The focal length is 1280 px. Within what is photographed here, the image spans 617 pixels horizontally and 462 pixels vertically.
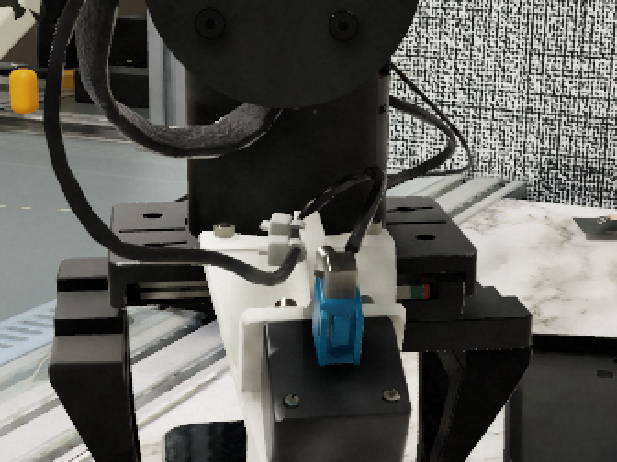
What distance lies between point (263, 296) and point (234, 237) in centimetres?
2.6

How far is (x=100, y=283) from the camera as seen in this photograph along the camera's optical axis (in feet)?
1.269

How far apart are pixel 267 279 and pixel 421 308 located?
0.088 meters

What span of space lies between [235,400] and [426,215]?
6.39 inches

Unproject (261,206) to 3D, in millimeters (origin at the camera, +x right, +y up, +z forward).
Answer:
(-12, 7, 344)

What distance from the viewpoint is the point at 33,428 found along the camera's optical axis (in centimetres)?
48.9

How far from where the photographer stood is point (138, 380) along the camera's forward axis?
0.540m

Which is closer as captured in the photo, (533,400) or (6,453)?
(6,453)

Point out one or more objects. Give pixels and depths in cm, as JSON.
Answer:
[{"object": "black phone case", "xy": [555, 435], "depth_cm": 47.5}]

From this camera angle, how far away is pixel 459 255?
349mm

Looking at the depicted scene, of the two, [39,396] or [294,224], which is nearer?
[294,224]

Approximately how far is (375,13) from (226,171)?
0.096 meters

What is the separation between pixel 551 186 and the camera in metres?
0.966

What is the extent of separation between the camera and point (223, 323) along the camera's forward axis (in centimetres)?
31.7

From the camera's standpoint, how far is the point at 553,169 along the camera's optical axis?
962 mm

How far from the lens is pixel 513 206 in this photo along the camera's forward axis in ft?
2.907

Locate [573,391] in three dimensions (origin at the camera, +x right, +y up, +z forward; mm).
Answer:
(109, -66, 517)

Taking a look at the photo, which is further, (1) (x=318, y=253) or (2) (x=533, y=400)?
(2) (x=533, y=400)
